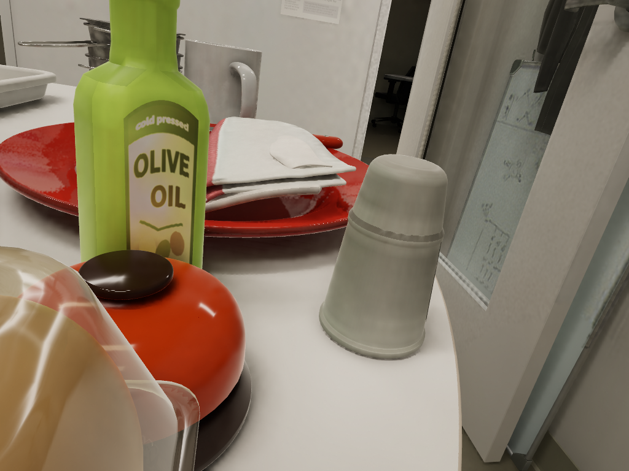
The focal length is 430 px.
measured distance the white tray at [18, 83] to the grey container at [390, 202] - 18.4 inches
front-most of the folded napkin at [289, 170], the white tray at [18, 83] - the folded napkin
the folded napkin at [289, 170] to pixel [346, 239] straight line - 3.5 inches
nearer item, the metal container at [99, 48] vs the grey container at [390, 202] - the grey container
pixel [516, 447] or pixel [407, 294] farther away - pixel [516, 447]
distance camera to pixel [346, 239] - 6.5 inches
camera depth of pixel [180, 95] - 5.4 inches
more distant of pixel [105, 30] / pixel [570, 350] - pixel [570, 350]
